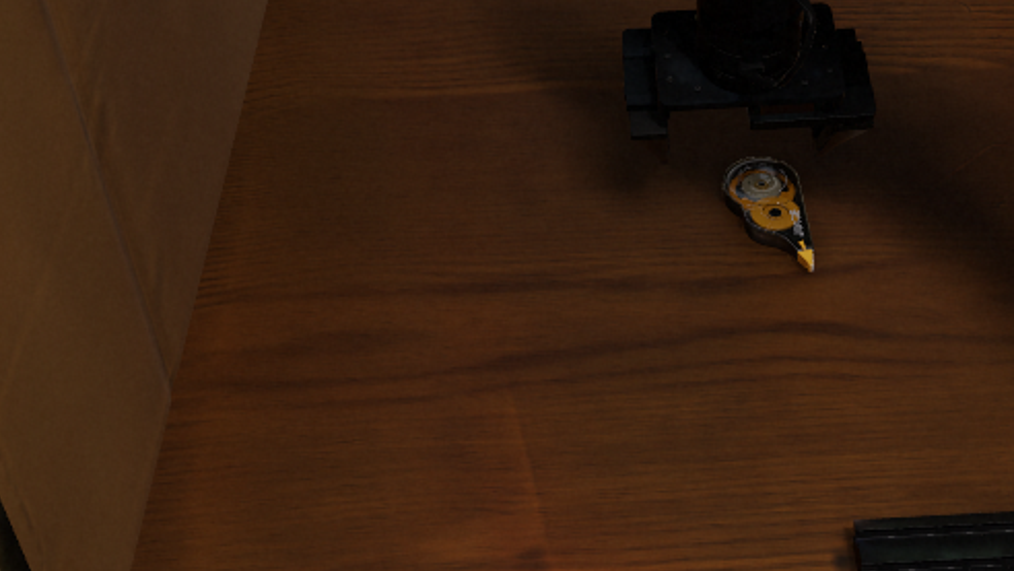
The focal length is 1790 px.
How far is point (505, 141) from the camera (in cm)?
115.3
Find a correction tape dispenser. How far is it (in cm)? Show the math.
Location: (784, 215)
Edges: (741, 222), (805, 208)
Apparent span = √((805 − 741)² + (222 − 208)²) = 66 px
Real span ≈ 3.9 cm
Depth = focal length × real span / apparent span = 1790 × 3.9 / 66 = 105.8 cm
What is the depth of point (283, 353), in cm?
100.4
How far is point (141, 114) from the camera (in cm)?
96.3
